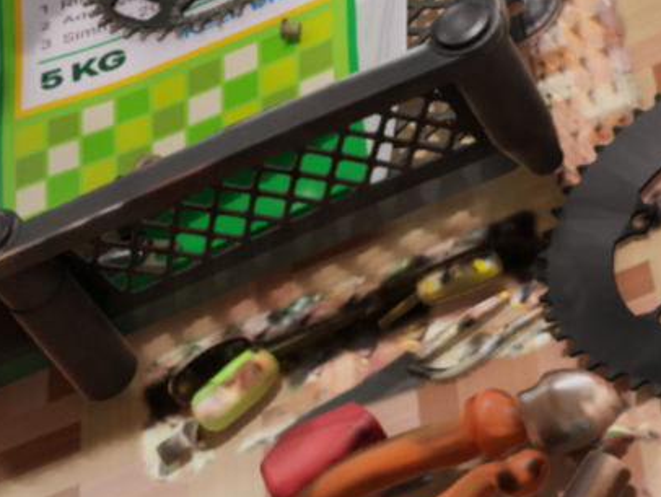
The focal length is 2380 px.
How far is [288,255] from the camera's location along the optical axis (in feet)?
3.723

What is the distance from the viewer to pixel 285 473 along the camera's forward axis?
1037 millimetres

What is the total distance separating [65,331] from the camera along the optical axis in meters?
1.117

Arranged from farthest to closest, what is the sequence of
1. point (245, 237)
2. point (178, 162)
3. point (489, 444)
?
1. point (245, 237)
2. point (178, 162)
3. point (489, 444)

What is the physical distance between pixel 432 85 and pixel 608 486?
0.193 meters

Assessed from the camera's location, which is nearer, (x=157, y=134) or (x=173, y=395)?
(x=173, y=395)

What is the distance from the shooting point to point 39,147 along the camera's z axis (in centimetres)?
127.3

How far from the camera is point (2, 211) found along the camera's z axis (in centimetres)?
109.7

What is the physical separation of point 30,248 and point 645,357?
28.1 centimetres

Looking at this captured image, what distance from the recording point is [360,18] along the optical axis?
1221 millimetres

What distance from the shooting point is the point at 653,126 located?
3.550ft

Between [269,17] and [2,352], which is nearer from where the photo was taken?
[2,352]

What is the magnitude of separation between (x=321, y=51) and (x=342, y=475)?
0.287m

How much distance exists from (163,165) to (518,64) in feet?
0.539

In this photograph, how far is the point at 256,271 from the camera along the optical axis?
1140 millimetres

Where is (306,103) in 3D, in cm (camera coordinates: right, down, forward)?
(-1.0, -6.3, 104.3)

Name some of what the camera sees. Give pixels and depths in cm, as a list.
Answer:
- black plastic crate [33,289]: 109.9 cm
- orange handled pliers [582,404]: 97.7 cm

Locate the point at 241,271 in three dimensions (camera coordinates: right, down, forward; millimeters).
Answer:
(-42, 11, 1140)
